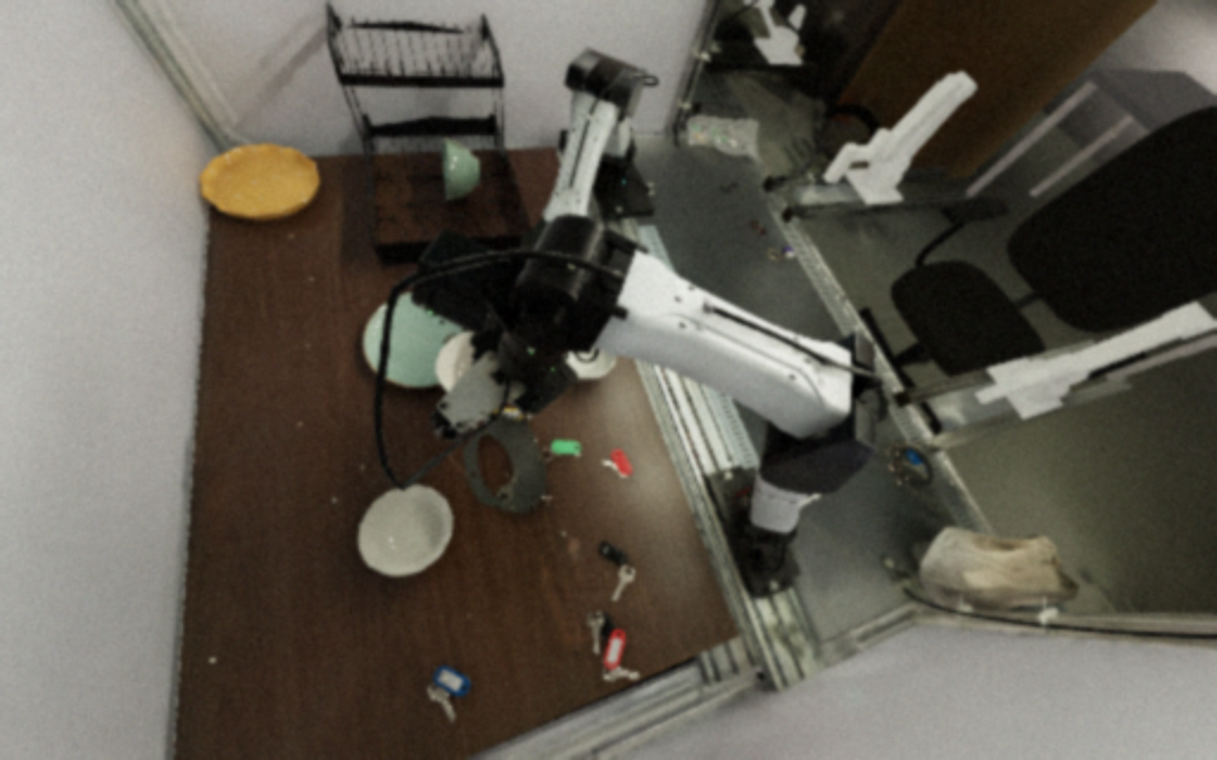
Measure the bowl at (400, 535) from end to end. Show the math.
True size: about 11.5 cm
Edges: (375, 501), (434, 560)
Size in the image = sqrt((434 - 375)^2 + (560 - 501)^2) = 83 px
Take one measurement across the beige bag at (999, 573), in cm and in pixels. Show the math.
True size: about 11.1 cm
Edges: (999, 539), (999, 610)
Size in the image = 610 - 539 = 71 px
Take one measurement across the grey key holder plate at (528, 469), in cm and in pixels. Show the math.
True size: about 12.1 cm
Edges: (465, 472), (541, 455)
Size in the image = sqrt((541 - 465)^2 + (472 - 455)^2) = 78 px
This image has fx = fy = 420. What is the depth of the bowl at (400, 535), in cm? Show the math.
Depth = focal length * true size / size in the image = 420 * 11.5 / 83 = 58.2 cm
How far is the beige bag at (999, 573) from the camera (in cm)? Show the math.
Depth = focal length * true size / size in the image = 420 * 11.1 / 71 = 65.7 cm
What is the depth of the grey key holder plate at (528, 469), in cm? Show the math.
Depth = focal length * true size / size in the image = 420 * 12.1 / 78 = 65.2 cm
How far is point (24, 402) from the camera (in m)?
0.413
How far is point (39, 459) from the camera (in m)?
0.416
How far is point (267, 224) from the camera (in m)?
0.801
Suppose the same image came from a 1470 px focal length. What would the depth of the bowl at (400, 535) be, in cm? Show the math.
Depth = focal length * true size / size in the image = 1470 * 11.5 / 83 = 203.7 cm
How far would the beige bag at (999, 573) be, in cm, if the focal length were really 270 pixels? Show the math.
Depth = focal length * true size / size in the image = 270 * 11.1 / 71 = 42.2 cm
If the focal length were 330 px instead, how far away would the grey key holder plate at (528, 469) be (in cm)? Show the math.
Depth = focal length * true size / size in the image = 330 * 12.1 / 78 = 51.2 cm
